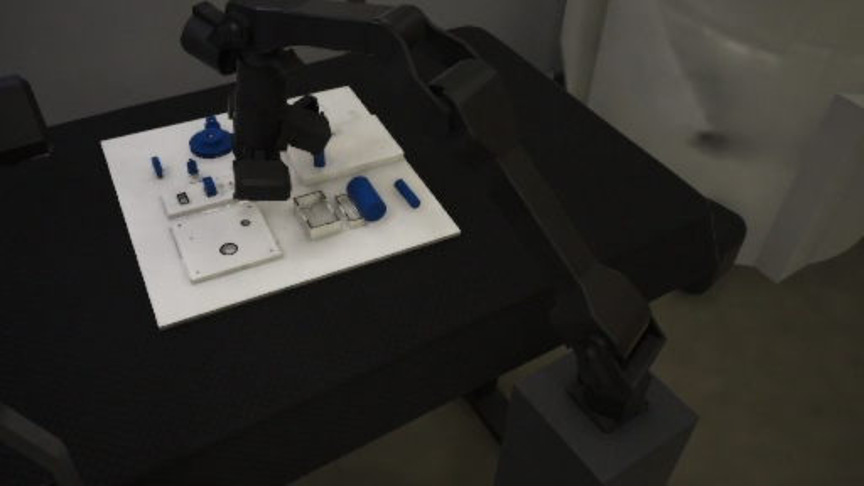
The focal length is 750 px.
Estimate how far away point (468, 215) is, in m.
1.00
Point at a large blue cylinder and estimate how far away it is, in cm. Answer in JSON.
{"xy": [377, 208], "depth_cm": 96.1}
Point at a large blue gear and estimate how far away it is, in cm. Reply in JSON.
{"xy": [201, 139], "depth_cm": 105.4}
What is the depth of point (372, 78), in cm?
124.3
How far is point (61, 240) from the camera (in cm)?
93.4
